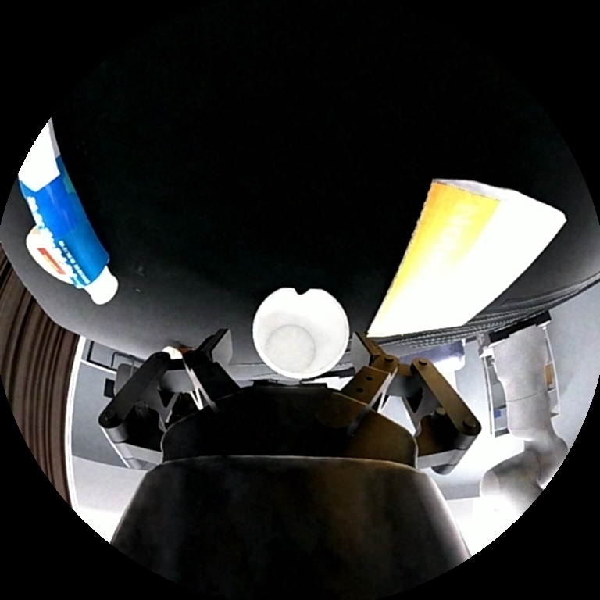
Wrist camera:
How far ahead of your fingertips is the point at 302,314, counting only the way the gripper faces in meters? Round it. 0.06
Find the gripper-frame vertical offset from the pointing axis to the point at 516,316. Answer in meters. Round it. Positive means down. +0.02
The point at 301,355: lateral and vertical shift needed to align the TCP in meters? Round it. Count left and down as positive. -0.01, +0.04
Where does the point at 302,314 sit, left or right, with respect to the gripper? right
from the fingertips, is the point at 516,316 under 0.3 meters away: No.
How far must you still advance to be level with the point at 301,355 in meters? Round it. 0.06
